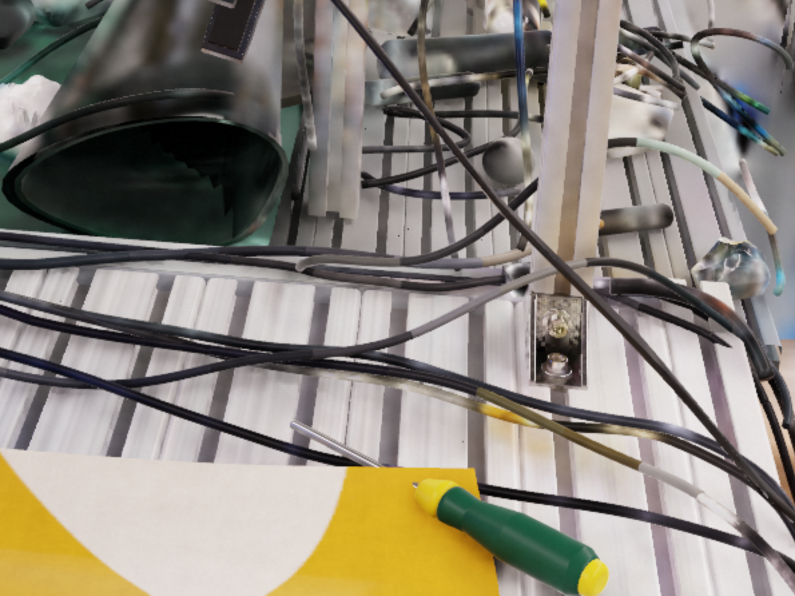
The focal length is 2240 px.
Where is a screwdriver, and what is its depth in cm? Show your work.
Pixel: (547, 547)
Opposite edges: (497, 558), (520, 512)
Apparent span = √((520 - 497)² + (558 - 512)²) = 51 px
Physical span ≈ 2.1 cm
Depth = focal length × physical span / apparent span = 2240 × 2.1 / 51 = 92.2 cm
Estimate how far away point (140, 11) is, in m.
1.422
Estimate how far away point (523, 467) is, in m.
1.014
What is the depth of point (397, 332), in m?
1.145
